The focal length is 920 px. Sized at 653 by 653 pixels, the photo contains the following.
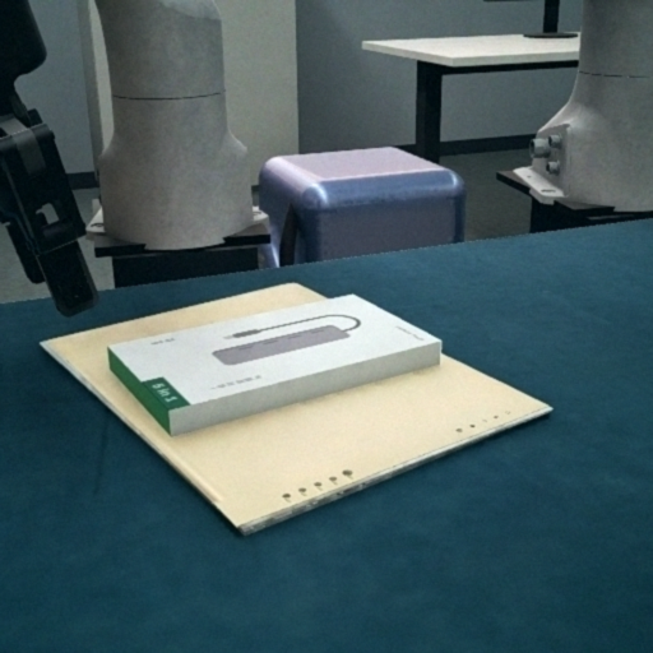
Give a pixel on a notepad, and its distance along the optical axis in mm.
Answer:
(380, 445), 507 mm

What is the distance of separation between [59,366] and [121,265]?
0.843ft

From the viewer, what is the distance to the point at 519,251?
2.840ft

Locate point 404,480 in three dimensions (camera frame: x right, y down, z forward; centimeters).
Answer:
(4.2, 8.1, 48.6)

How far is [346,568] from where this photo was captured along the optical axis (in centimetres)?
41.6

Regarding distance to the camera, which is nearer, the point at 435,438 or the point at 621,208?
the point at 435,438

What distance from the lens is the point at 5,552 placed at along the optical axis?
0.430 metres

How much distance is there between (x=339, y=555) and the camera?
1.393 ft

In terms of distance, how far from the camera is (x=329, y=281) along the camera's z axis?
793 millimetres

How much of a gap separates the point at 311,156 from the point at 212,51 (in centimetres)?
32.0

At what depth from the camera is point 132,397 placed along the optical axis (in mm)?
569

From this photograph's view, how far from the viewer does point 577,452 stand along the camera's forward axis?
0.511 metres

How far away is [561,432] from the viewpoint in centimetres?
53.2

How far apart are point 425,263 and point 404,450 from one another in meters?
0.361

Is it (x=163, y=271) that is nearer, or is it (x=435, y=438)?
(x=435, y=438)

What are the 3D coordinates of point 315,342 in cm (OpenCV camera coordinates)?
(-0.7, 1.0, 60.2)

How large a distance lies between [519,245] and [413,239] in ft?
0.649

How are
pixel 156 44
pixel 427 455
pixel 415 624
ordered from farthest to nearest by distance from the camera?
pixel 156 44, pixel 427 455, pixel 415 624
